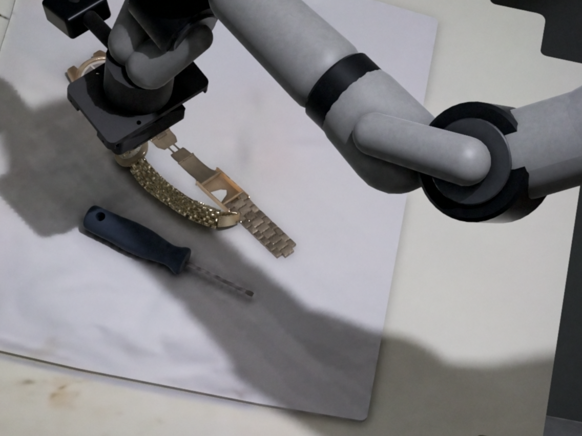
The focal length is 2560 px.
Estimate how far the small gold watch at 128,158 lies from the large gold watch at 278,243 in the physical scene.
~0.15 m
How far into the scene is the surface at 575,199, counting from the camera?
~2.32 m
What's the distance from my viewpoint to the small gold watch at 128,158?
~2.27 m
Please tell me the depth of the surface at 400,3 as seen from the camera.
~2.45 m
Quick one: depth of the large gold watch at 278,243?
~2.24 m
